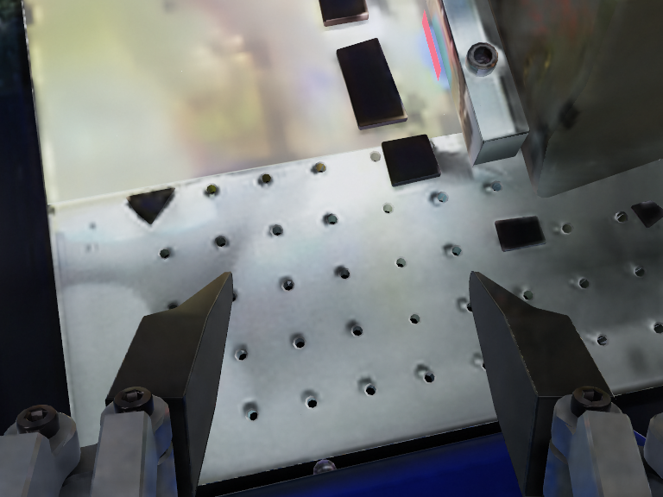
**Which is at less depth: pixel <578, 402> or the metal jig block near <473, 80>?**
Pixel <578, 402>

**Say the depth of pixel <337, 301>. Report lengths in cm. Roughly is fine.**
33 centimeters

**Next, the distance between pixel <578, 402> and the metal jig block near <473, 80>. Report lengths in cm. Roughly is fine.**
24 centimeters

**Which of these is closer to the viewer: pixel <3, 264> or pixel <197, 338>?**
Pixel <197, 338>

**Determine whether pixel <359, 406> is positioned at a distance of less than 16 centimeters from the camera. Answer yes or no.**
No

**What's the z-distance of pixel <403, 42> from the camera? Report lengths in cm. Roughly is fine.**
36 centimeters

